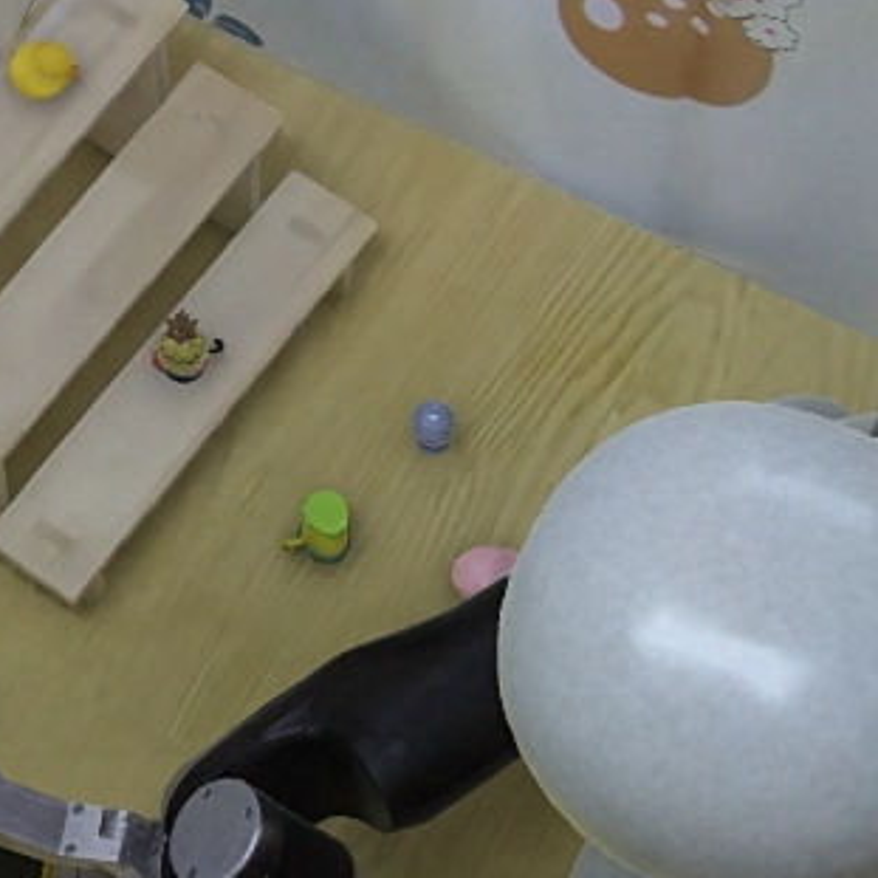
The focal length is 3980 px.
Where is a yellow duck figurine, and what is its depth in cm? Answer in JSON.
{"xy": [40, 66], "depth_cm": 222.6}
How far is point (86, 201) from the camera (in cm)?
228.4
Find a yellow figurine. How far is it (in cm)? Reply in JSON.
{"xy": [182, 365], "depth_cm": 226.9}
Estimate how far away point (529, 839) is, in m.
2.20
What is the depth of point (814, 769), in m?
1.42
